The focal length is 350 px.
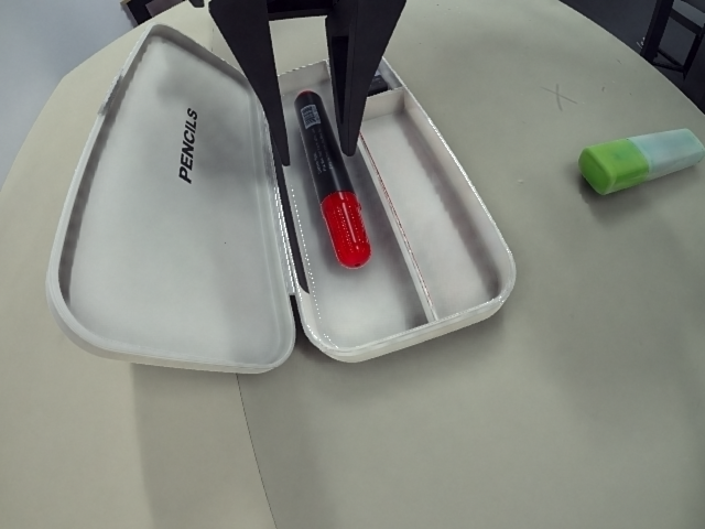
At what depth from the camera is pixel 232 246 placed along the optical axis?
0.440 ft

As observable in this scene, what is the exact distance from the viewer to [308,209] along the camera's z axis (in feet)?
0.581

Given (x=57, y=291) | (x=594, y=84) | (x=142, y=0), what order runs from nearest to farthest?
(x=57, y=291)
(x=594, y=84)
(x=142, y=0)

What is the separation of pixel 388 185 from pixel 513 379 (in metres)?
0.111

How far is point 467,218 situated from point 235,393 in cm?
13.4

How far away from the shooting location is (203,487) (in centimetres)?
12.3

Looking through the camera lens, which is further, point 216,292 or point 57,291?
point 216,292

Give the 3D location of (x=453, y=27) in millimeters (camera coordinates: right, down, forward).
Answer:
(90, -212, 251)

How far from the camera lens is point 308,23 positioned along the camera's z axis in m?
0.294

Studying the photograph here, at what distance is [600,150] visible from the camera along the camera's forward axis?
143 millimetres

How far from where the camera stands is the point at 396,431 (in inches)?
4.87

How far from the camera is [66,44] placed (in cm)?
55.9

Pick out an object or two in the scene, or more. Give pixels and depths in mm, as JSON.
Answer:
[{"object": "black marker", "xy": [321, 146], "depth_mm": 171}]

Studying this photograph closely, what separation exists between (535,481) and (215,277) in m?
0.145

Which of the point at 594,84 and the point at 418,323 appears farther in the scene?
the point at 594,84

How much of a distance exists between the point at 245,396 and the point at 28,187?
40.8 cm

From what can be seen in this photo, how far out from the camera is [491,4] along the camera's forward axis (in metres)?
0.270

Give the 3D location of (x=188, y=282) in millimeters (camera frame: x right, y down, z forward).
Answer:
(-55, 6, 108)
